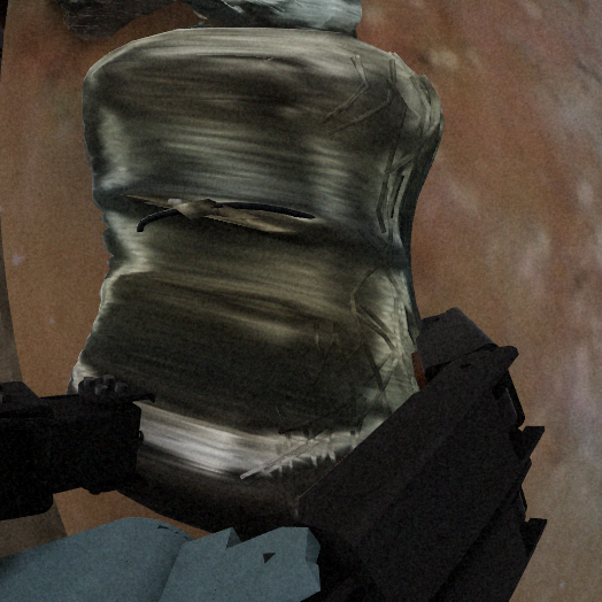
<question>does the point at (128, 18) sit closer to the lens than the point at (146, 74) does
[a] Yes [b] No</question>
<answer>[b]</answer>
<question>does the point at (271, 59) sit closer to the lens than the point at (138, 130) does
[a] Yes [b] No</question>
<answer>[a]</answer>
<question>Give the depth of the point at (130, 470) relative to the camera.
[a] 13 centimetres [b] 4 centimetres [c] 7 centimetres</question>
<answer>[a]</answer>
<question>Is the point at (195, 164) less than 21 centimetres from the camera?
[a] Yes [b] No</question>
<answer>[a]</answer>
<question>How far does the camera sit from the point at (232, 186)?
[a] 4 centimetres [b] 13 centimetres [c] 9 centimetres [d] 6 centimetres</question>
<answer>[b]</answer>
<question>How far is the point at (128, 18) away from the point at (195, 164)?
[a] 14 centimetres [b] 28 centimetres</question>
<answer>[a]</answer>
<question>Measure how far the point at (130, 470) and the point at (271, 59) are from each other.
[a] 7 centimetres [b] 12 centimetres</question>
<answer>[b]</answer>
